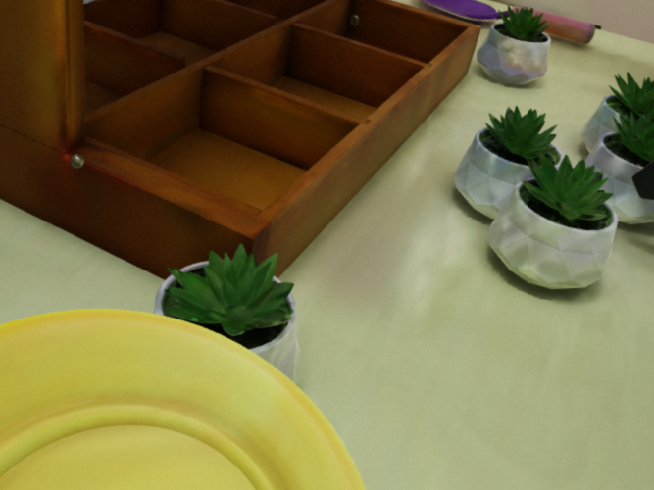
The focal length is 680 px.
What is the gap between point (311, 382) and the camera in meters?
0.300

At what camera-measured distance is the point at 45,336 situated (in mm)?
125

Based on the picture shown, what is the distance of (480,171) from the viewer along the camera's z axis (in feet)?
1.390

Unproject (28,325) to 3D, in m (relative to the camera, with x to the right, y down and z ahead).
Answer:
(-0.055, 0.015, 0.124)

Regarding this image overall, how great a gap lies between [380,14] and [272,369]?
21.83 inches

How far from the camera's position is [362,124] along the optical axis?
40.7 centimetres

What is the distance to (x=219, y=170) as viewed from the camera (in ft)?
1.393

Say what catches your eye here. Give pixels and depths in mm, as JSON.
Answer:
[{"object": "purple trowel", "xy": [456, 3], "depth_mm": 830}, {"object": "succulent", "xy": [526, 42], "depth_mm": 618}]

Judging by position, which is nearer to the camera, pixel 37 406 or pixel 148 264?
pixel 37 406

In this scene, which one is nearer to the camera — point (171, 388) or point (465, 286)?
point (171, 388)

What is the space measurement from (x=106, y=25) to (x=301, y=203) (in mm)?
293

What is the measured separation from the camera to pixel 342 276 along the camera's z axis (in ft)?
1.193

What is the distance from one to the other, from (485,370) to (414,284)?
0.208 ft

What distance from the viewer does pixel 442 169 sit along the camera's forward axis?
0.484 m

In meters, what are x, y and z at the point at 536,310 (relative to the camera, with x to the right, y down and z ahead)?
(0.110, 0.034, 0.371)

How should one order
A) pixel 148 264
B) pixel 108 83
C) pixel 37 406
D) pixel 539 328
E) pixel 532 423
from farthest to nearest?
pixel 108 83, pixel 539 328, pixel 148 264, pixel 532 423, pixel 37 406

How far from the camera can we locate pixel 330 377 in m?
0.304

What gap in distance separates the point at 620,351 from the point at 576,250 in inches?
2.12
